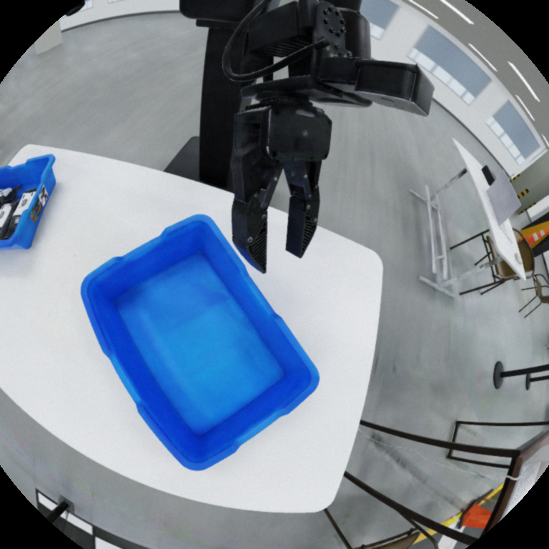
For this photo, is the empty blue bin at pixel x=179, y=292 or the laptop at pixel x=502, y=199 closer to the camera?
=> Out of the empty blue bin at pixel x=179, y=292 and the laptop at pixel x=502, y=199, closest to the camera is the empty blue bin.
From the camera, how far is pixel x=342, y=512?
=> The range from the camera to pixel x=342, y=512 is 824 millimetres.
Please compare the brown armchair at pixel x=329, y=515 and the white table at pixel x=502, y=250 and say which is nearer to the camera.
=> In this photo, of the brown armchair at pixel x=329, y=515 and the white table at pixel x=502, y=250, the one closer to the camera is the brown armchair.
